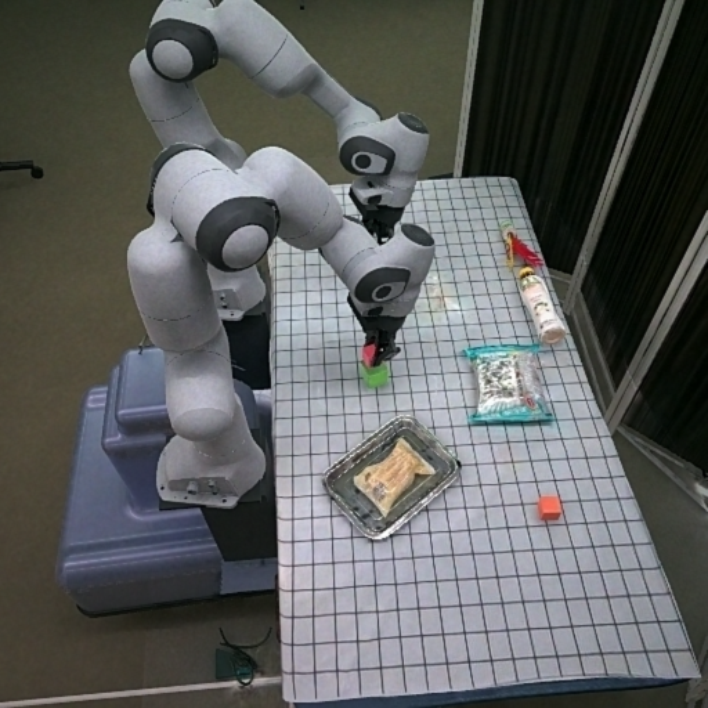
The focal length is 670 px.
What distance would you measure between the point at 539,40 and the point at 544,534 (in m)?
1.419

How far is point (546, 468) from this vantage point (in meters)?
1.382

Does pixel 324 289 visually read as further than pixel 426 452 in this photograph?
Yes

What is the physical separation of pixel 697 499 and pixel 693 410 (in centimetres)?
35.8

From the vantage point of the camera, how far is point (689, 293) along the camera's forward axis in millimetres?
1712

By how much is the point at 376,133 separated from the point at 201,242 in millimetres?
600

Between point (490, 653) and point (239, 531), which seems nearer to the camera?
point (490, 653)

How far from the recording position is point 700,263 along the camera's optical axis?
1.633m

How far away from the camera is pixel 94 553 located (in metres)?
1.637

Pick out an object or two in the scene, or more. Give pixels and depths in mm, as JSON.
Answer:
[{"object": "metal tray", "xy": [430, 448], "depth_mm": 1410}, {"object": "green cube", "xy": [382, 371], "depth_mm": 1480}, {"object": "white bottle", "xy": [530, 281], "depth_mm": 1625}]

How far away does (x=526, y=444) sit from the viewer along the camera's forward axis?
141.7cm

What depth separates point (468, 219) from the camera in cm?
186.3

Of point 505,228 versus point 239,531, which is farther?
point 505,228

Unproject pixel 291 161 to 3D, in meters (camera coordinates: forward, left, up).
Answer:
(0.923, 0.087, 0.266)

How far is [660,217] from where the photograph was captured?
1826mm

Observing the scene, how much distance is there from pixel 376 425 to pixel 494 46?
127.7 centimetres

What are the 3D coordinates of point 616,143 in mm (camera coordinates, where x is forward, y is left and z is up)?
(2029, -794, 639)

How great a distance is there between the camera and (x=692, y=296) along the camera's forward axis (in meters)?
1.711
